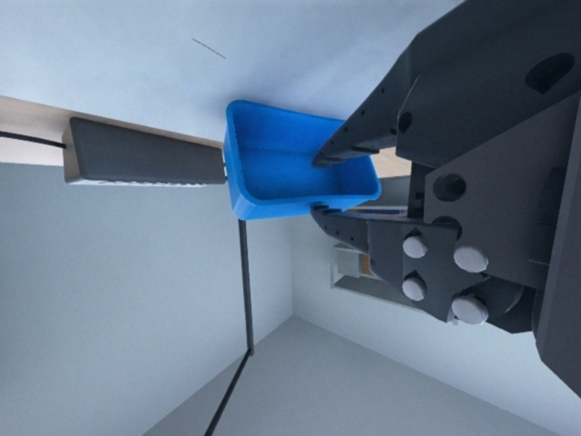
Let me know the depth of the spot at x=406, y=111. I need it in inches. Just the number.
1.7

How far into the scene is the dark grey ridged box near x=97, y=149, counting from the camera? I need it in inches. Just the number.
5.5

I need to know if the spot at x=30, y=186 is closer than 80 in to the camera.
yes

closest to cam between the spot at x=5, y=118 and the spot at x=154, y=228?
spot at x=5, y=118

